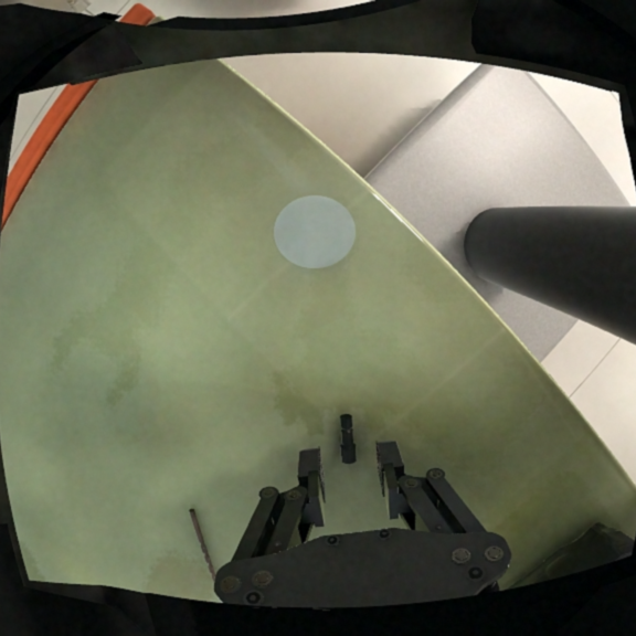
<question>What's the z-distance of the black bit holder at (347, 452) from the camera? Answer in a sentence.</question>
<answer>Relative to the camera, the black bit holder sits at a depth of 18.4 centimetres.</answer>
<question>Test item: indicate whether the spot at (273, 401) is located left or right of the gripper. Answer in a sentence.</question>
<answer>Relative to my fingers, the spot at (273, 401) is on my left.</answer>
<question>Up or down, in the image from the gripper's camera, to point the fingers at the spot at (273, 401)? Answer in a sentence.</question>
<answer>The gripper, to aim squarely at the spot at (273, 401), must move in the image up.</answer>
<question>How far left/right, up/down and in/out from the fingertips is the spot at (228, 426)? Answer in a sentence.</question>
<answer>The three-part move needed to put the fingertips on the spot at (228, 426) is 5.6 centimetres to the left, 0.3 centimetres up and 1.8 centimetres forward.</answer>
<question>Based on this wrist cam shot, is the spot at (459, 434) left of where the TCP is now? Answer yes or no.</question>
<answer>No.</answer>
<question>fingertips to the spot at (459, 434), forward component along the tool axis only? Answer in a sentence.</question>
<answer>Looking down the gripper's axis, the fingertips are behind the spot at (459, 434) by 1.5 centimetres.</answer>
